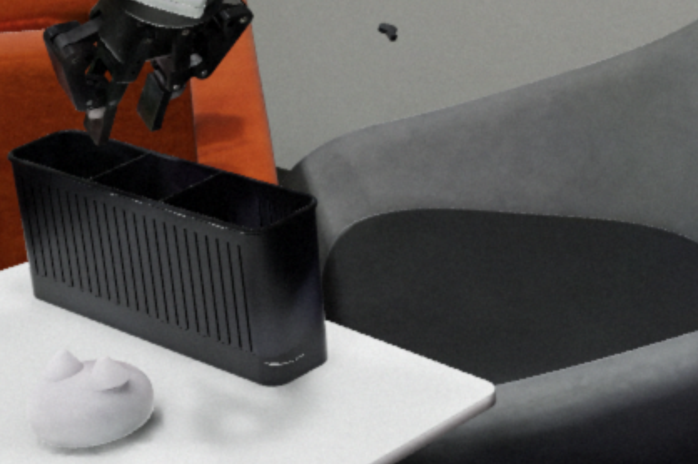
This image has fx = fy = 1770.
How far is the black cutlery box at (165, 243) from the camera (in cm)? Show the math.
Physical size ≈ 10.8 cm
Opposite edges: (145, 315), (189, 160)
Size in the image = √((189 - 145)² + (315 - 160)²) = 161 px
Distance = focal length × physical size / size in the image = 1770 × 10.8 / 161 = 118.7 cm
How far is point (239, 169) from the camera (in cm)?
164.8
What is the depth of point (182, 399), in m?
1.123
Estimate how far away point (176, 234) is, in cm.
114.7
